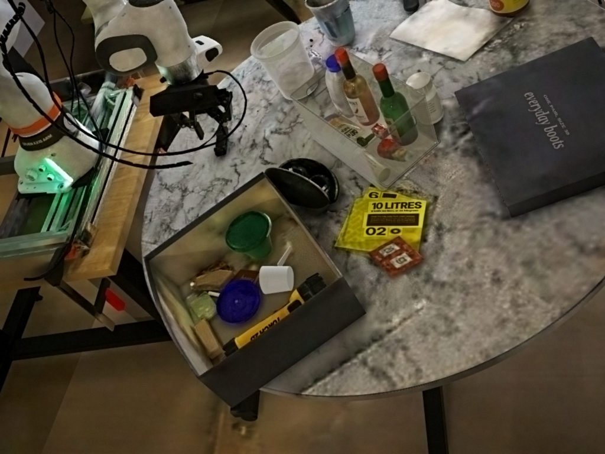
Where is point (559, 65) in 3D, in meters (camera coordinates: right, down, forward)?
(0.467, -0.293, 1.207)

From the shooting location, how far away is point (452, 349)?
996 millimetres

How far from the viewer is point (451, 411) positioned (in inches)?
66.60

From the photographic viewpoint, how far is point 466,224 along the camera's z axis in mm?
1121

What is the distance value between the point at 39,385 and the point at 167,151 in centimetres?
117.5

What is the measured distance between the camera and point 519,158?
111.8cm

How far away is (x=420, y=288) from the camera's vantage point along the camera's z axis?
1.081 m

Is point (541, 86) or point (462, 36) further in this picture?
point (462, 36)

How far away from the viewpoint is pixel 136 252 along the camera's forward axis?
186.8 cm

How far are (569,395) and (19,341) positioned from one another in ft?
5.951

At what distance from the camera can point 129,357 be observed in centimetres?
221.7

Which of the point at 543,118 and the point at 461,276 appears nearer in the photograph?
the point at 461,276

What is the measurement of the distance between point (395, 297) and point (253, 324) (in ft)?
0.841

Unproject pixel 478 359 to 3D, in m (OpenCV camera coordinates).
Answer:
(0.257, 0.193, 0.970)

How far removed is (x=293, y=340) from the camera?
1.049m

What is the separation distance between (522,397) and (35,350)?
160.9 centimetres

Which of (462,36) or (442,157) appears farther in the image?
(462,36)
